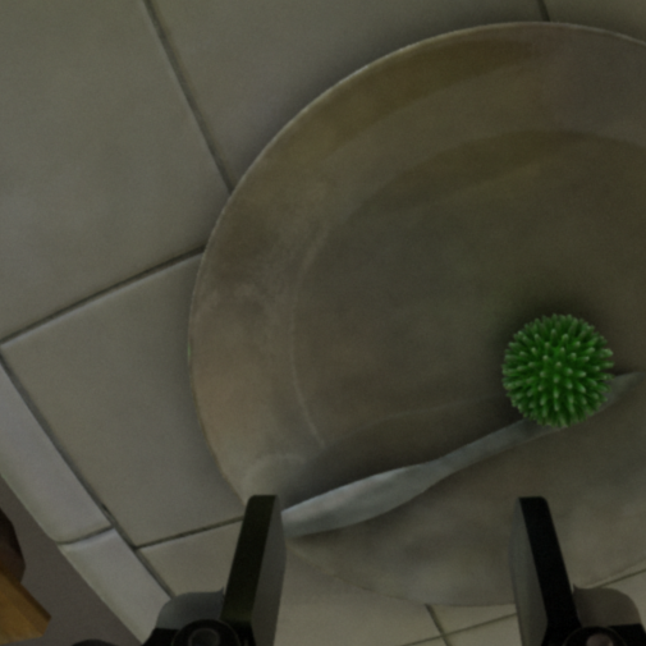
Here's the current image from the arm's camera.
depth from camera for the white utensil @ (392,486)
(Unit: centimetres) 22.2 cm
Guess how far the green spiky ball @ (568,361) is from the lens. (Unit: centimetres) 18.9 cm
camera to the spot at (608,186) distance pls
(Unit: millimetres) 192 mm
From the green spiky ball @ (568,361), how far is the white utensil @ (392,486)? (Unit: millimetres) 76 mm
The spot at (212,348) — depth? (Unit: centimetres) 20.0 cm
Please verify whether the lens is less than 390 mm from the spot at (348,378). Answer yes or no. yes
